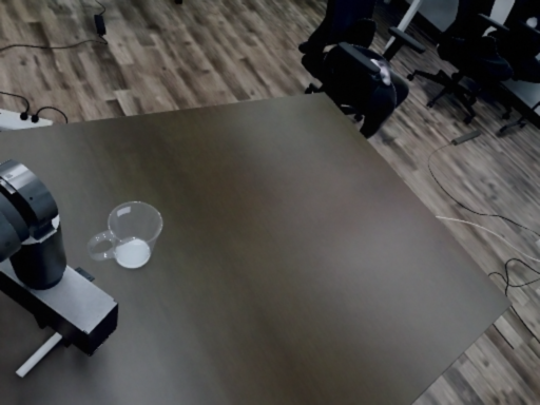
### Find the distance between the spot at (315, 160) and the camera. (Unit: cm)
Roughly 100.0 centimetres from the viewpoint.

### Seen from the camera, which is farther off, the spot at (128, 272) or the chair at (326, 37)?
It would be the chair at (326, 37).

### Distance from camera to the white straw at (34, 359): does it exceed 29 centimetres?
Yes

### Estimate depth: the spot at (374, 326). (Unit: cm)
The spot at (374, 326) sits about 74.4 centimetres away.

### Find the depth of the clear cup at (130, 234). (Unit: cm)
I'd estimate 66.7 centimetres.

